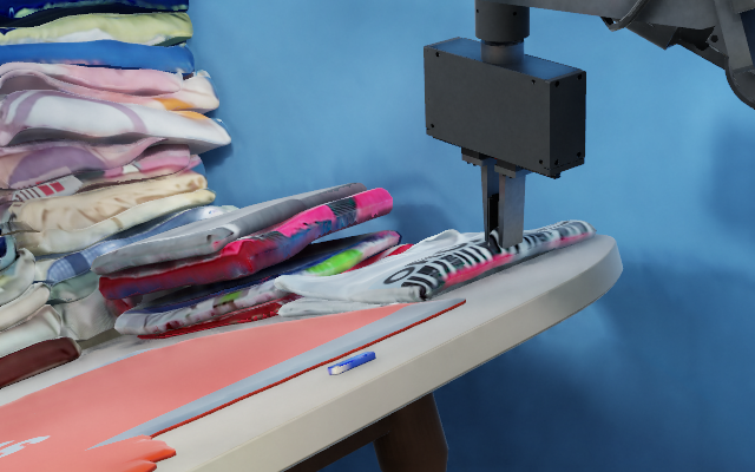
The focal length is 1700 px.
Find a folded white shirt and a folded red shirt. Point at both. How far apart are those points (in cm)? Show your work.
Folded white shirt: pixel (479, 259), depth ≈ 149.5 cm
Folded red shirt: pixel (234, 257), depth ≈ 165.9 cm
Gap across the image ≈ 22.9 cm
Depth gap = 165.9 - 149.5 = 16.4 cm
Distance = √(gap across the image² + depth gap²) = √(22.9² + 16.4²) = 28.2 cm
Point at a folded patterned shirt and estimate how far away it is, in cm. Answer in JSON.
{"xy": [183, 318], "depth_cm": 172.1}
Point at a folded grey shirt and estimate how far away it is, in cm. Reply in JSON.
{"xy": [249, 216], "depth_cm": 170.1}
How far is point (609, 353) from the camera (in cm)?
177.6
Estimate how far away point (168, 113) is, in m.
1.946
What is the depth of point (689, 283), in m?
1.700
